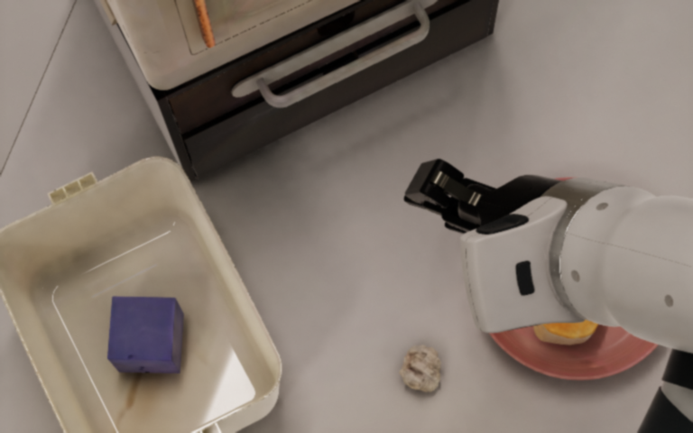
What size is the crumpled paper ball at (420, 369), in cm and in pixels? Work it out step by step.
Real size ≈ 4.0 cm
Edge pixels: (415, 389), (427, 347)
Apparent size = √((427 − 415)² + (389 − 347)²) = 44 px
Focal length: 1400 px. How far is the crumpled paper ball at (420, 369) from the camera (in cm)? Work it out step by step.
Distance = focal length × real size / apparent size = 1400 × 4.0 / 44 = 127.3 cm
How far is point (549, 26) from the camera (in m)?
1.425
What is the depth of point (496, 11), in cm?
137.4
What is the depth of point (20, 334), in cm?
119.8
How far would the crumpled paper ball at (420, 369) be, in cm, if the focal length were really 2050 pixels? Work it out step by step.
Distance = focal length × real size / apparent size = 2050 × 4.0 / 44 = 186.4 cm
